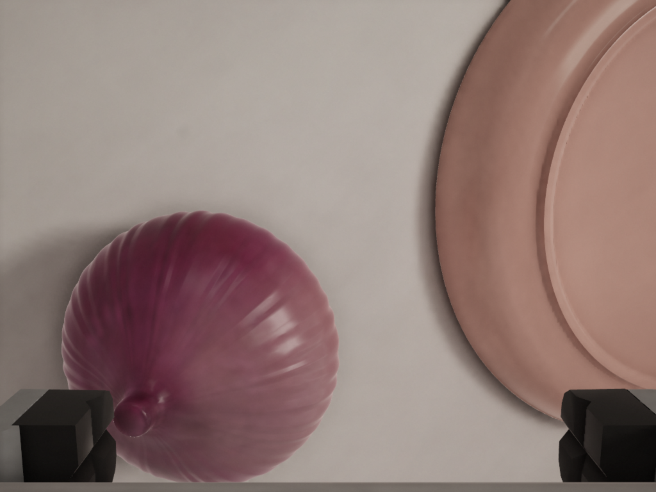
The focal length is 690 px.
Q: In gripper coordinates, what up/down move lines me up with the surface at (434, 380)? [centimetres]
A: down: 4.1 cm
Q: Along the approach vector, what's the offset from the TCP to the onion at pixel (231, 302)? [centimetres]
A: 4.4 cm
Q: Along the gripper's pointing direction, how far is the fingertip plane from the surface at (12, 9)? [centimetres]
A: 8.5 cm
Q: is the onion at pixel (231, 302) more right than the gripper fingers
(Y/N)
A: N
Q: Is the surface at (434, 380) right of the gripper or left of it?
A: right
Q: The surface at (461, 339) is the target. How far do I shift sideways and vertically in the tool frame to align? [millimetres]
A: right: 47 mm, down: 26 mm
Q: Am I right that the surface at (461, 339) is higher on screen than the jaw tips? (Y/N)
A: Y
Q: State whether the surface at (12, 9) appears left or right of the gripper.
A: left
